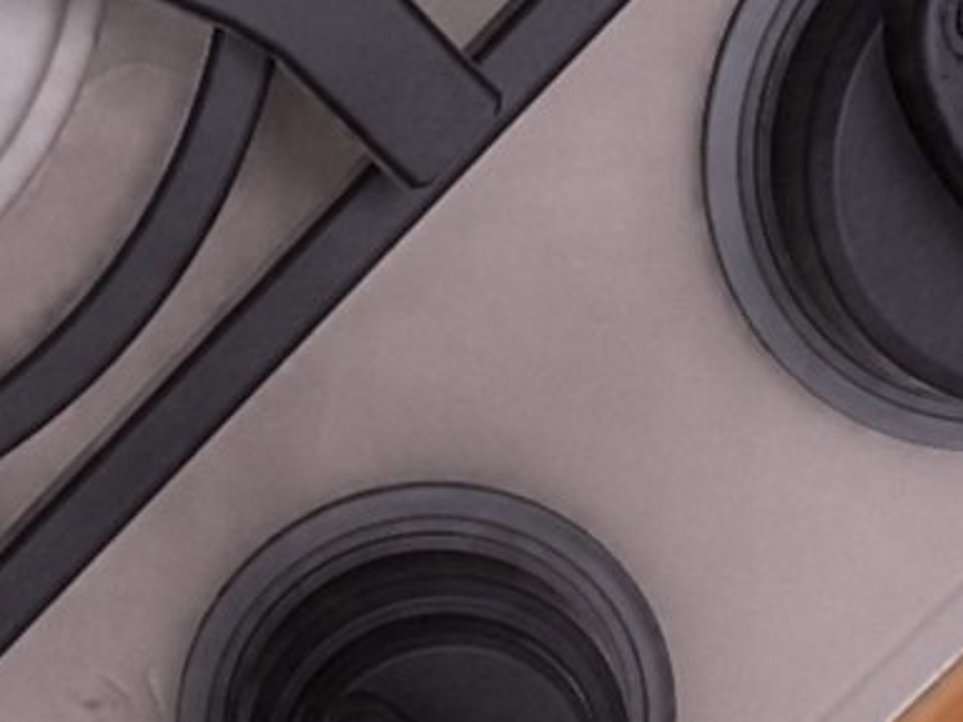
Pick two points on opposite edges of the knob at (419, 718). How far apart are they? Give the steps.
Actual size ≈ 5.2 cm
Edge pixels: (175, 718), (676, 718)
Size in pixels = 676 − 175 = 501 px
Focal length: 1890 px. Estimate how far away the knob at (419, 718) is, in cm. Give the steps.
Distance = focal length × actual size ÷ size in pixels = 1890 × 5.2 ÷ 501 = 19.6 cm
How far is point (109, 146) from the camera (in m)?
0.181
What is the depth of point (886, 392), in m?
0.191
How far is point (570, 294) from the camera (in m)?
0.188
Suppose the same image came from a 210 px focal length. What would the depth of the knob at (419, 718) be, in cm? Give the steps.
Distance = focal length × actual size ÷ size in pixels = 210 × 5.2 ÷ 501 = 2.2 cm
